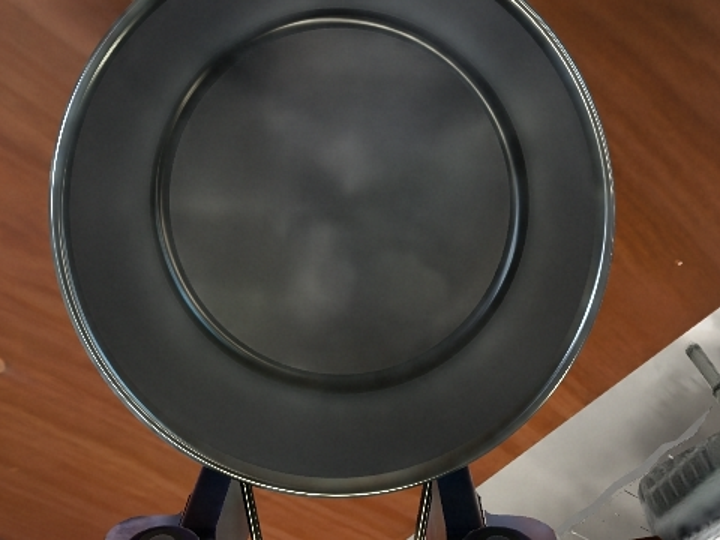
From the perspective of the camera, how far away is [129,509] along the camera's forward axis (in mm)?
347

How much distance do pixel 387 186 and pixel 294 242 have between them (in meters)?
0.026

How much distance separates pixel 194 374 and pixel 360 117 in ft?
0.237

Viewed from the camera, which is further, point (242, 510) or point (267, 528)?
point (267, 528)

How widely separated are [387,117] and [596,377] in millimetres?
177

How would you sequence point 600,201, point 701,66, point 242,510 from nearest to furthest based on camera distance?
1. point 600,201
2. point 242,510
3. point 701,66

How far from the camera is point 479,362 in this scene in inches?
8.00

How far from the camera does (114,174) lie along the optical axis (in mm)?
186

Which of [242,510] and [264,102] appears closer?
[242,510]

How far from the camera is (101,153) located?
0.571 feet

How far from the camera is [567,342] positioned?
0.530 feet

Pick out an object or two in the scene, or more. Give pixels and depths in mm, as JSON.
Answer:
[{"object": "silver pot", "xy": [275, 276], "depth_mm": 225}]

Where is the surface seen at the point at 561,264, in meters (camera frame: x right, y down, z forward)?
(0.039, -0.001, 0.182)

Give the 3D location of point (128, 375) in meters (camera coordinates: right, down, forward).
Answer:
(-0.040, 0.018, 0.163)

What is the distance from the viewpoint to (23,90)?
240mm

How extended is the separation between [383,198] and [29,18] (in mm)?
97

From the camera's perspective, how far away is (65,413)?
1.019 ft

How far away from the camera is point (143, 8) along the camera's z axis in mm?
154
